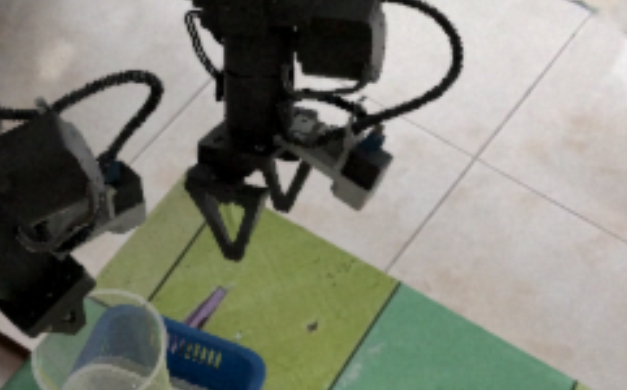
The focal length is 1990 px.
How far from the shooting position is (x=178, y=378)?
1828mm

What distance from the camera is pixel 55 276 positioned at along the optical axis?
4.913ft

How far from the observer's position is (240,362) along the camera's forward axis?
1.807 m

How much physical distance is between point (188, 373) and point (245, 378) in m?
0.060

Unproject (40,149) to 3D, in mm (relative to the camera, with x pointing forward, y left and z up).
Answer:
(1400, 192, 32)

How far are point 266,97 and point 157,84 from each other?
0.154 meters

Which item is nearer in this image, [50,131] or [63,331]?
[50,131]

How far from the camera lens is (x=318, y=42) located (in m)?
1.559

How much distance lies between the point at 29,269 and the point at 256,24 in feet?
0.839

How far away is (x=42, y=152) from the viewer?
1398 mm

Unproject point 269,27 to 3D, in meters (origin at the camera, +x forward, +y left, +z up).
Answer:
(1.548, 0.034, 0.130)

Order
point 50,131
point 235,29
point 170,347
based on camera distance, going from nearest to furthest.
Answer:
1. point 50,131
2. point 235,29
3. point 170,347

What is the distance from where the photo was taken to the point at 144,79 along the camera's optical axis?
56.98 inches

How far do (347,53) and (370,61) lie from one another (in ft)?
0.063

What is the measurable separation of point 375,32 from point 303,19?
59 millimetres

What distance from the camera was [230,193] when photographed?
1586 mm

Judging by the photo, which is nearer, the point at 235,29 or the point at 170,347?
the point at 235,29

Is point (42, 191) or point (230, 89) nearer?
point (42, 191)

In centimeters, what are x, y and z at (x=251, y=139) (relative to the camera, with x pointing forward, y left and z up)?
(160.8, 5.0, 4.5)

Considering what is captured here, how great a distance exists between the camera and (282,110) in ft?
5.214

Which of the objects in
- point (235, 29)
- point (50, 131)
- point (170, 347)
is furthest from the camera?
point (170, 347)

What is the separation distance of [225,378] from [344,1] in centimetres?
43.1

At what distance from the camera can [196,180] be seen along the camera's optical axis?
1.594 m
